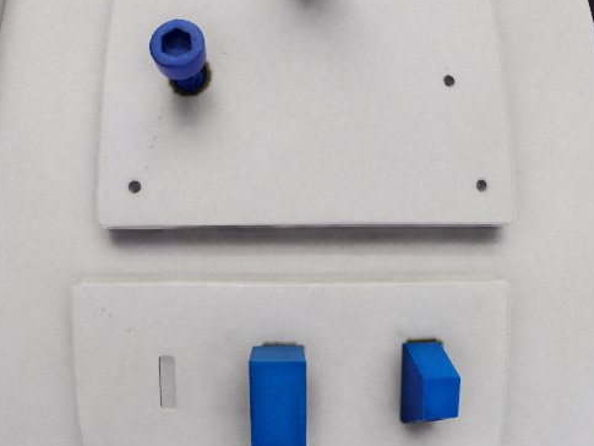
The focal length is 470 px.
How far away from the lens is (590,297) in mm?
127

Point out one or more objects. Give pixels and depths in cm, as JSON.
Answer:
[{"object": "blue rectangular plug", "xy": [284, 395], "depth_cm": 9.5}, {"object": "blue small block", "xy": [437, 377], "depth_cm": 9.8}, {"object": "small blue fastener", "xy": [167, 50], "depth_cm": 10.1}]

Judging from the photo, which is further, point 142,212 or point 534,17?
point 534,17

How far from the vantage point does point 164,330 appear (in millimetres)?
111

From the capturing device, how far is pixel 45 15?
12.4 cm

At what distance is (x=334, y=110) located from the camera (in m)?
0.12

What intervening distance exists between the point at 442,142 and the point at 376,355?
2.27 inches

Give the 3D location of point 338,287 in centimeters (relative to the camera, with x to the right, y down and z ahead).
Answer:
(1.0, 1.6, 11.4)

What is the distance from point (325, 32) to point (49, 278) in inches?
4.01

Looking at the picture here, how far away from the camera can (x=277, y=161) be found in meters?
0.12

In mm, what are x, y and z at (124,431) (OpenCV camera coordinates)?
(-45, 54, 108)

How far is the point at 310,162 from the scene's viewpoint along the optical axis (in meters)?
0.12

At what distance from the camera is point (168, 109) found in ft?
0.38

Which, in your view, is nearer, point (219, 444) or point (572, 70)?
point (219, 444)

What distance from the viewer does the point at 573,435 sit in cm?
12.4

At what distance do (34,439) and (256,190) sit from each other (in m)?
0.10

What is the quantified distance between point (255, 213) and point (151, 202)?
2.6cm
